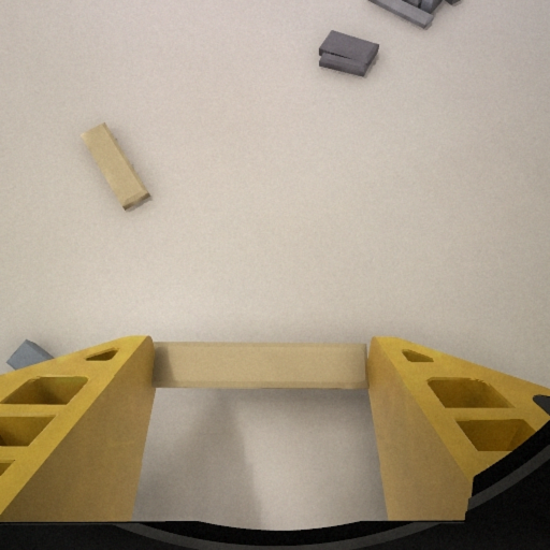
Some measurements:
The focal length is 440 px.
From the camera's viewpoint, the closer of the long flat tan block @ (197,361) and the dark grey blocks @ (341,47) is the long flat tan block.
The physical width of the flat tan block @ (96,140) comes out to 1.1 cm.
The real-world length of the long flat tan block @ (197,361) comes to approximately 5.1 cm.
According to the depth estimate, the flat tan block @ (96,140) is 17.2 cm from the camera.
